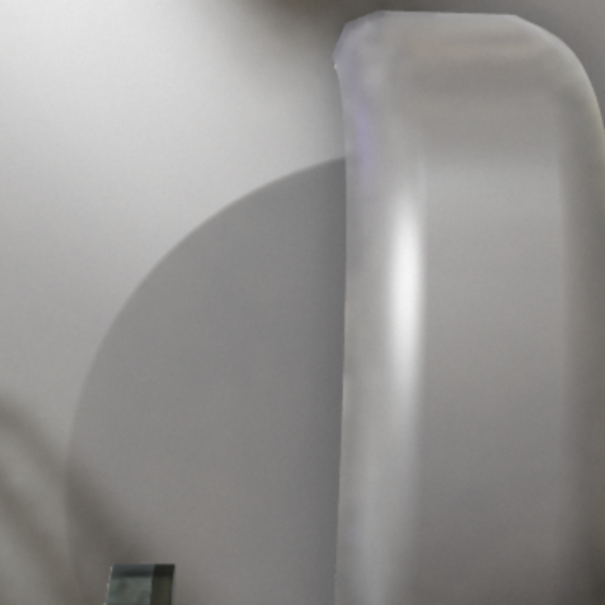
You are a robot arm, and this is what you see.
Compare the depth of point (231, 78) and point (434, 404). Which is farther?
point (231, 78)
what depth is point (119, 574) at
around 14.7 centimeters
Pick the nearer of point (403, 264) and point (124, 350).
point (403, 264)
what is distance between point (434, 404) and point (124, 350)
around 5.9 centimeters
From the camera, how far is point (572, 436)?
around 14.0 centimeters
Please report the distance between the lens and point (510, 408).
around 14.0 centimeters
